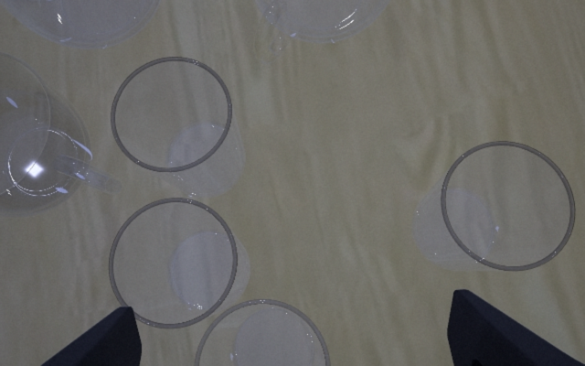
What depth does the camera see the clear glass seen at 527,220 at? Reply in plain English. The camera is 23.3 cm from the clear glass seen at 527,220.
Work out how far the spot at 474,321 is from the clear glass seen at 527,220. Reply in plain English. Best guess: 15.9 cm.
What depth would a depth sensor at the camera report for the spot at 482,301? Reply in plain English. Its depth is about 9.9 cm.
